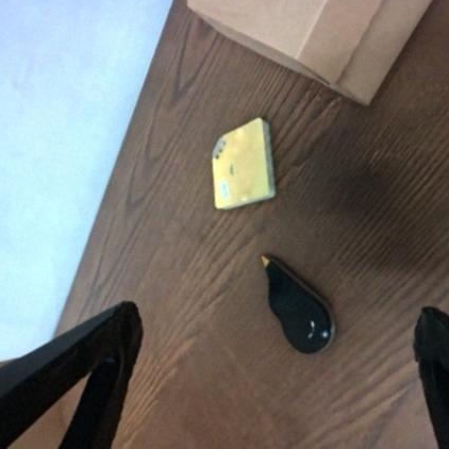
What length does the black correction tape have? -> 9.0 centimetres.
